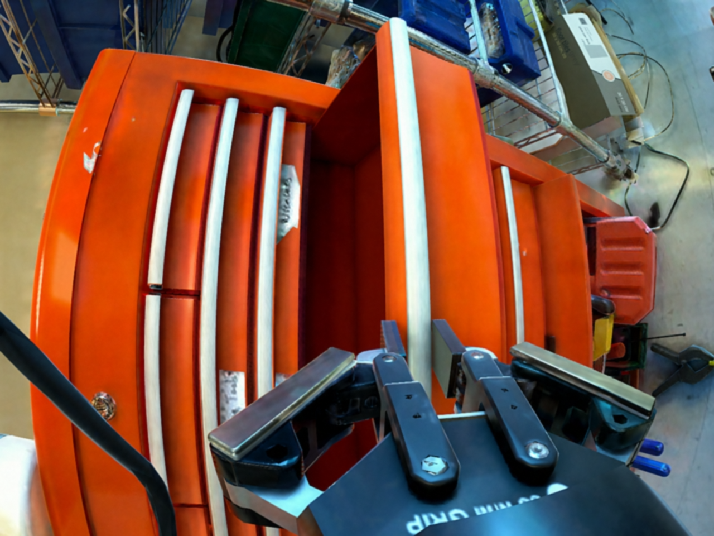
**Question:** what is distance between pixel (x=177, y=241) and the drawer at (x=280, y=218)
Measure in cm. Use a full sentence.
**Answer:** From pixel (x=177, y=241) to the drawer at (x=280, y=218) it is 9.4cm.

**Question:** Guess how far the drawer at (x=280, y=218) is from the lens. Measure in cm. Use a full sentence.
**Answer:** Along the camera's viewing axis, the drawer at (x=280, y=218) is 30.9cm out.

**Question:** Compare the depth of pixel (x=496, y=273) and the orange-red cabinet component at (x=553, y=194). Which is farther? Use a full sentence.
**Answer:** Seen from the camera, of pixel (x=496, y=273) and the orange-red cabinet component at (x=553, y=194) the further one is the orange-red cabinet component at (x=553, y=194).

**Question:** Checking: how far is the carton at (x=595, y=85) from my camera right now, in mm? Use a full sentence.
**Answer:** In this image, the depth of the carton at (x=595, y=85) is roughly 549mm.

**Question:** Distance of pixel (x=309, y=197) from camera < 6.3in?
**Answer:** nope

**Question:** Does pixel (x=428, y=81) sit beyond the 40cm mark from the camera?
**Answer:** nope

